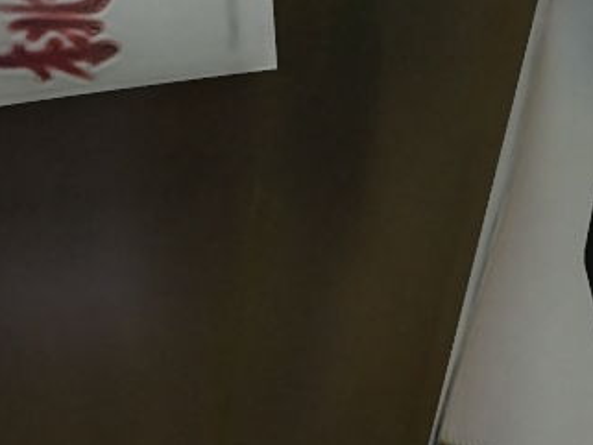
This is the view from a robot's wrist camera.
Distance from the spot at pixel (205, 368) to the spot at pixel (82, 52) in centimetres? Leave out the unit.
9.4
Distance from the spot at pixel (423, 322) to the spot at pixel (135, 294) in centimetres? Leave out the unit.
8.5
Distance from the spot at pixel (259, 242) to the spot at pixel (481, 139) in centimetres? Leave out the unit.
6.5
What is the depth value of the spot at pixel (318, 285) in centimetres? Leave out the unit.
21.2
What depth does the camera see the spot at pixel (135, 294) at in centimetres? Leave out the unit.
19.7
Which is closer: the spot at pixel (259, 242), the spot at pixel (82, 52)?
spot at pixel (82, 52)
Compute the depth of the spot at pixel (481, 139) in camera coordinates. Report lengths in centimetres. Leave out the unit.
20.4
What is the depth value of the spot at pixel (205, 368) in centimetres? Leave out the unit.
21.5
